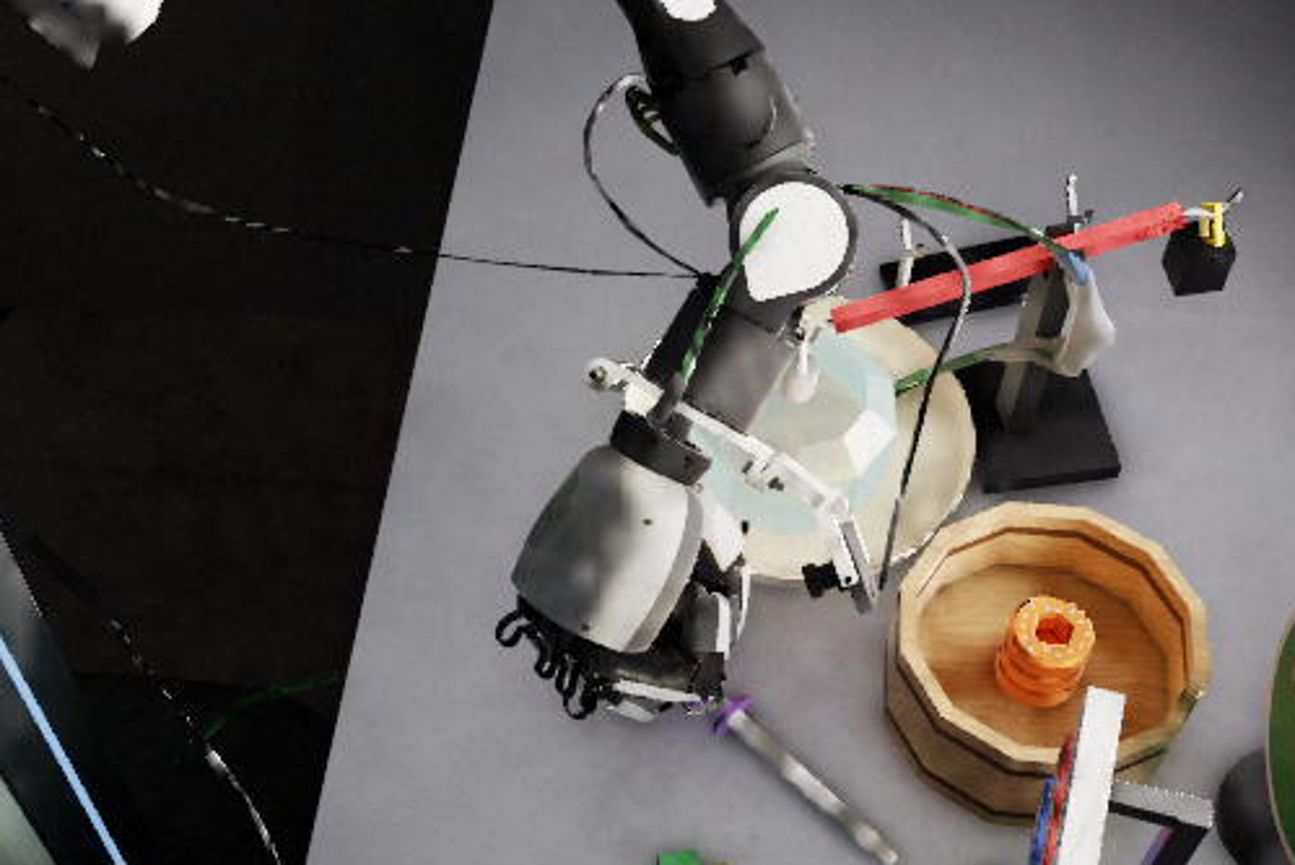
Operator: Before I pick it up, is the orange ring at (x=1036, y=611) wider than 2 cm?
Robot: Yes.
